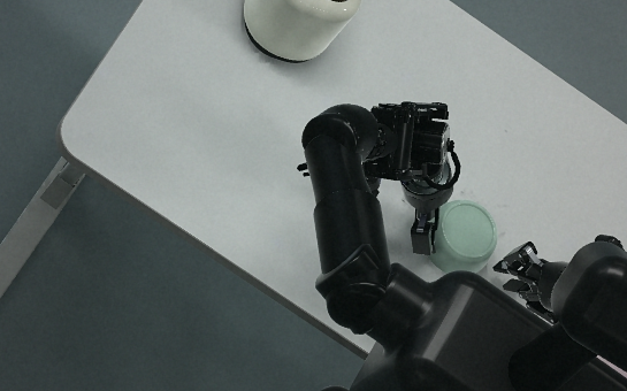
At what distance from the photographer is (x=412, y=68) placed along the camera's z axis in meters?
4.66

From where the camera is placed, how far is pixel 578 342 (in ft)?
12.31

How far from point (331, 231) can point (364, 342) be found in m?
0.52

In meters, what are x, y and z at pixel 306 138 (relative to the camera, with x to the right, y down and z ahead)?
(-0.009, -0.076, 4.102)

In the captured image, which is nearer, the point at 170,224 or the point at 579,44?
the point at 170,224

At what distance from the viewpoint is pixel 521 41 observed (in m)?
5.66

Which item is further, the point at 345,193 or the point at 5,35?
the point at 5,35

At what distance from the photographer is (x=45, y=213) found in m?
5.12

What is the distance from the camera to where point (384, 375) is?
154.88 inches

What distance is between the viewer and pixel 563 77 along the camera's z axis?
567.1cm

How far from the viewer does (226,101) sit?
4518mm

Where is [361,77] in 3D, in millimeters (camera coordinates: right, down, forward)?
(73, -177, 4620)

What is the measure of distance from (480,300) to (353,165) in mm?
265

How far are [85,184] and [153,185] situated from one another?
2.683 feet

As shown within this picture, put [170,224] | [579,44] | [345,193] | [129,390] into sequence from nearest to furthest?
[345,193], [170,224], [129,390], [579,44]

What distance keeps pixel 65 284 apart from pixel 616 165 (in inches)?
39.11

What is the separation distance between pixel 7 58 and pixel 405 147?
3.997ft

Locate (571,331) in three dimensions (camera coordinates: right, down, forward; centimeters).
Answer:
(31.4, 16.6, 374.3)

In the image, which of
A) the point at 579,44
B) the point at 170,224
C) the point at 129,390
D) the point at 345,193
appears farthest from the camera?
the point at 579,44

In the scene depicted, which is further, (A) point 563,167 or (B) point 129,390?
(B) point 129,390

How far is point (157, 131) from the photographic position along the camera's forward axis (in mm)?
4457

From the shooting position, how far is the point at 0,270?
5.05 meters

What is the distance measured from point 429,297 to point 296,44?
0.70 meters
